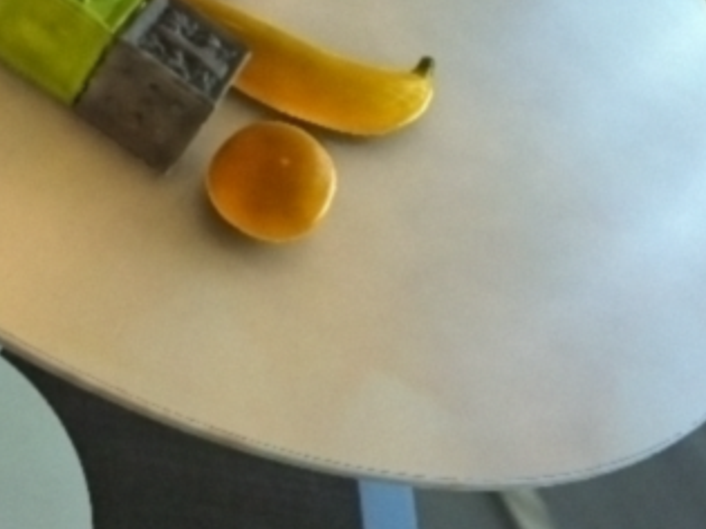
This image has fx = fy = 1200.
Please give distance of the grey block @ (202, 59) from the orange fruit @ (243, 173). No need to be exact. 0.06 m
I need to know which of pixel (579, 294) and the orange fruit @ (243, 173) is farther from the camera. pixel (579, 294)
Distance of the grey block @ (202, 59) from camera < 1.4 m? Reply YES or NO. YES
